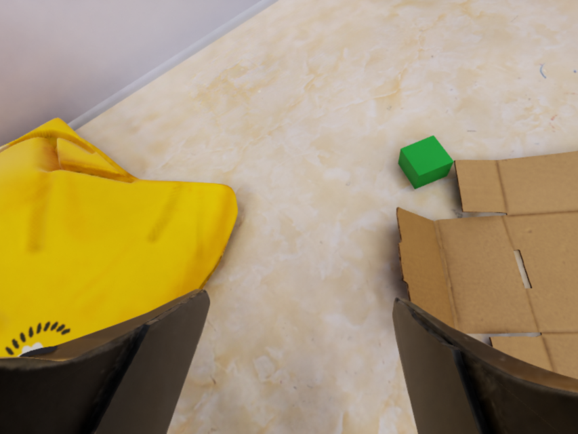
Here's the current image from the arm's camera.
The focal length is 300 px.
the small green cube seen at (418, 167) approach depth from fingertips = 5.5 inches.
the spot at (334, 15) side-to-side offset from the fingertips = 1.1 inches to the right.
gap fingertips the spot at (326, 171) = 7.0 inches.
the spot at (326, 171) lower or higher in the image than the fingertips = Higher.
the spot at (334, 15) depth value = 15.8 inches.
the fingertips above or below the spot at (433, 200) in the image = Below.
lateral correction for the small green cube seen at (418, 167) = Right.
